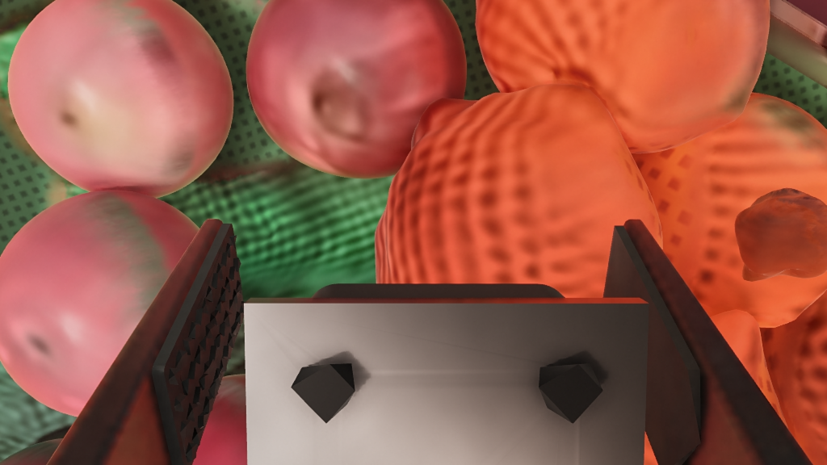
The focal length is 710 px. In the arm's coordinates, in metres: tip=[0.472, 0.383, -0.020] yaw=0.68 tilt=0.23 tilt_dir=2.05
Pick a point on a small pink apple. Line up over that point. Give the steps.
Small pink apple: at (98, 68)
Spot straight below the gripper: (410, 201)
Gap right in the image ≈ -0.103 m
Gap up in the image ≈ 0.040 m
Image right, in the arm's axes = (cos(yaw), sin(yaw)) = (cos(0.68), sin(0.68)) = (0.778, 0.629)
Image up, in the arm's axes = (-sin(yaw), cos(yaw)) = (-0.629, 0.778)
Move = gap right × image right + gap up × image up = -0.103 × (0.778, 0.629) + 0.040 × (-0.629, 0.778) = (-0.105, -0.034) m
New position = tip + move = (0.472, 0.383) + (-0.105, -0.034) = (0.367, 0.349) m
Distance to move = √((-0.105)² + (-0.034)²) = 0.110 m
Lined up to begin with (within 0.02 m)? 0.110 ≥ 0.02, so no
